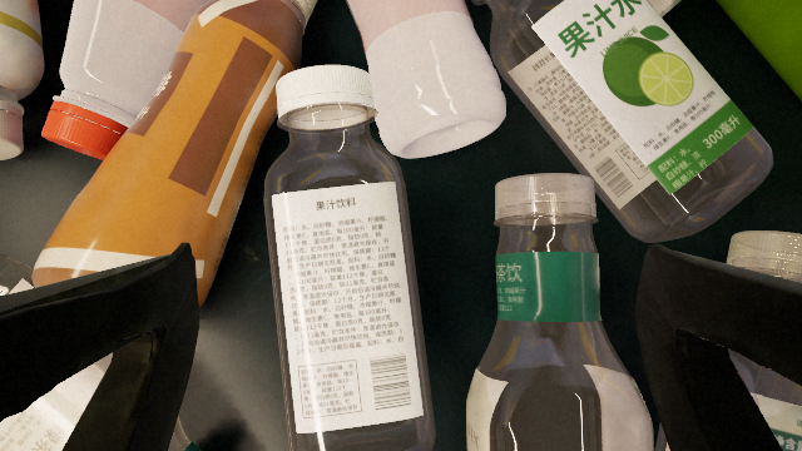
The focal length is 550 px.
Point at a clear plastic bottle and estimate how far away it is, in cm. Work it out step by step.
Position in the image: (355, 196)
Edges: (273, 287), (415, 272)
Size in the image = √((415 - 273)² + (287 - 272)²) = 143 px
Actual size ≈ 5.2 cm
Depth = focal length · actual size / size in the image = 550 · 5.2 / 143 = 20.0 cm
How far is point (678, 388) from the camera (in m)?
0.080
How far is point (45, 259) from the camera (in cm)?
19.3
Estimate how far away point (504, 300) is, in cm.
21.7
